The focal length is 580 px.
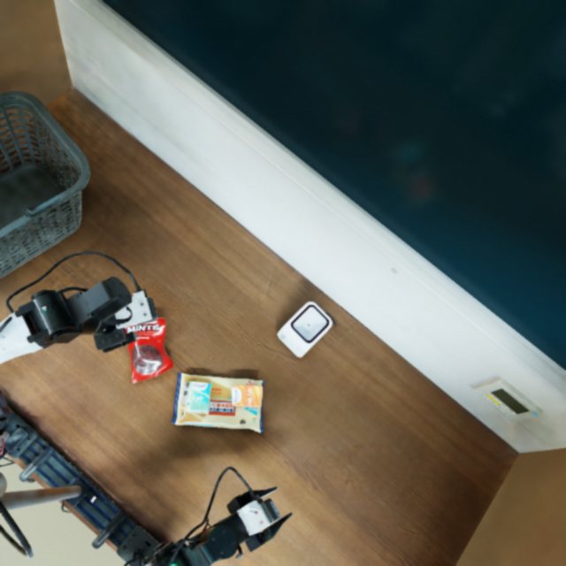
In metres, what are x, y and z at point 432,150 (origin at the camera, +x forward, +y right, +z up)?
(1.007, 0.258, 0.229)

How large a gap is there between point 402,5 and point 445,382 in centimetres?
99.1

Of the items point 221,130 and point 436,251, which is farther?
point 221,130

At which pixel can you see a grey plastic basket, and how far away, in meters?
(25,217), 1.234 meters

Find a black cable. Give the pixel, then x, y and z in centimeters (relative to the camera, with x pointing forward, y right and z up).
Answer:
(10,521), at (48.7, -22.8, -19.9)

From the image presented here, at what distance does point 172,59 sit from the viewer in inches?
51.40

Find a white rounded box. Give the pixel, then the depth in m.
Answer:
(309, 314), 1.510 m

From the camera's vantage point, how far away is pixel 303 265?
1564 mm

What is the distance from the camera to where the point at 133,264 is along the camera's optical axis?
1.526 metres

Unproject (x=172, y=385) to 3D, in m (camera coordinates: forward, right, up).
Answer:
(1.440, -0.274, -0.253)

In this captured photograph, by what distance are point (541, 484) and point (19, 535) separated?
1219 mm

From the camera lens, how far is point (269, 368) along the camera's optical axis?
1.501 metres

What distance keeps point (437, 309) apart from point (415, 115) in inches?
19.09

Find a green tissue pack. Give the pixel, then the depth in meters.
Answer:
(202,392), 1.394 meters

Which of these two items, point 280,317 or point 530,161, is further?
point 280,317

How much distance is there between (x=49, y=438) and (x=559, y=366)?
114.0 centimetres

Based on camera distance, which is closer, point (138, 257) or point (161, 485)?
point (161, 485)

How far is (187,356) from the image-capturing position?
147.1 centimetres

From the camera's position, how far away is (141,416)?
1.401 meters

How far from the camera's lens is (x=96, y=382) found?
1.409 metres

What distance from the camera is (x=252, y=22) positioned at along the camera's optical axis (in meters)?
1.061
